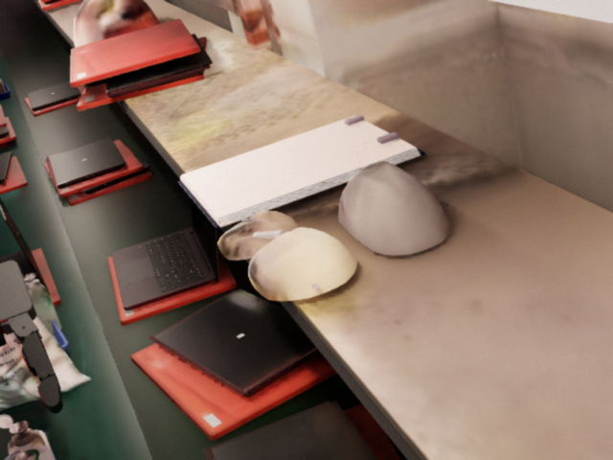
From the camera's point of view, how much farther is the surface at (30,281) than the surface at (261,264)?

3.4 feet

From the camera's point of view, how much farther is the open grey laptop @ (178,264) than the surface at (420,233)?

4.0 feet

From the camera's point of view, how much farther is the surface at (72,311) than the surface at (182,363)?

1.1 feet

